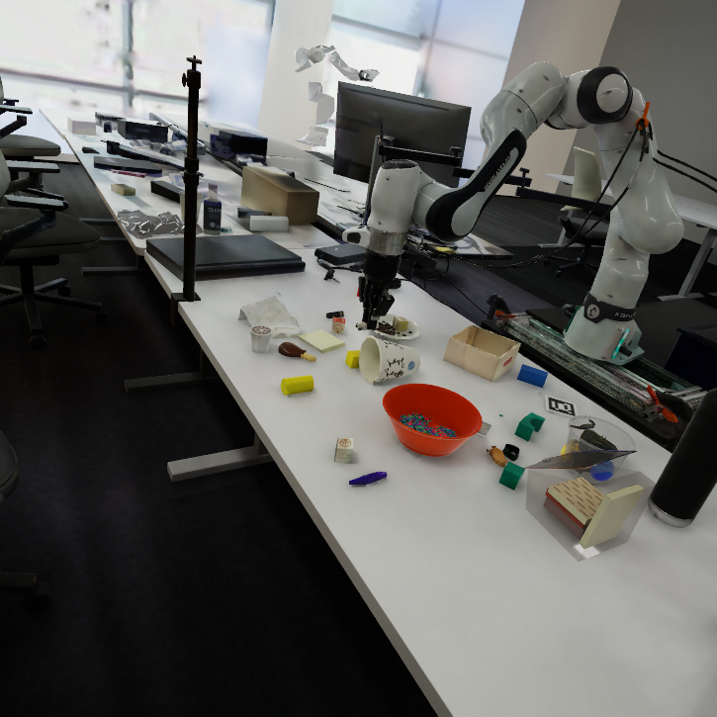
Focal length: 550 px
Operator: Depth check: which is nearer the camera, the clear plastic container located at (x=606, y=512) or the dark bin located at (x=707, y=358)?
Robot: The clear plastic container
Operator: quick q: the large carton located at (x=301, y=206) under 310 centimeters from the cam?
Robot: Yes
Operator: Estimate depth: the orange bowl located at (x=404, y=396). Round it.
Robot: 103 centimeters
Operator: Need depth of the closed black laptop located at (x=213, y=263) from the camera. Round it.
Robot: 150 centimeters
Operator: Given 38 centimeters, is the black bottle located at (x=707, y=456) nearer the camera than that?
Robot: No
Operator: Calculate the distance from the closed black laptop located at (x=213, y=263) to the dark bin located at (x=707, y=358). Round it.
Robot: 129 centimeters
